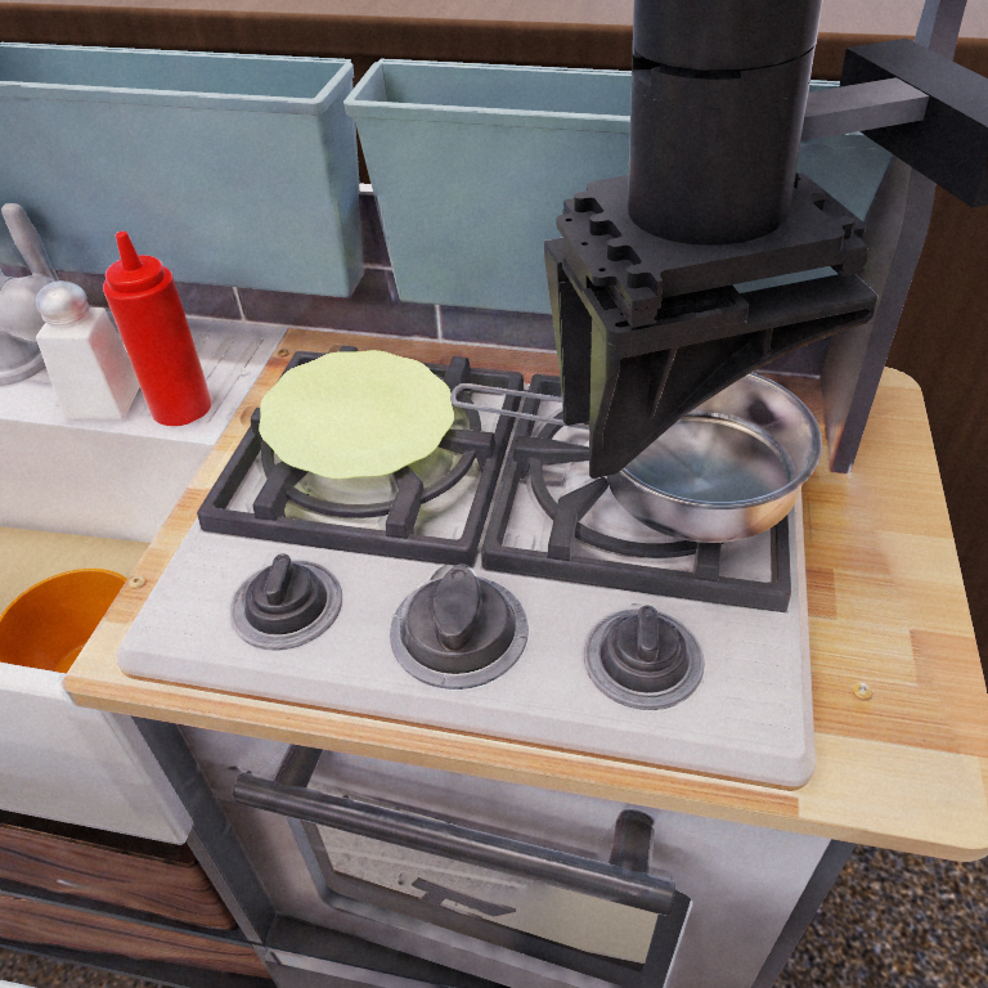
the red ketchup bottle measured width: 1.4 inches.
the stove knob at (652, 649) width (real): 1.3 inches.
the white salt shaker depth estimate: 18.6 inches.
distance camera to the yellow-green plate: 17.6 inches.
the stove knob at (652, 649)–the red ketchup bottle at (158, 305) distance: 11.8 inches.
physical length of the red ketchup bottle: 4.4 inches.
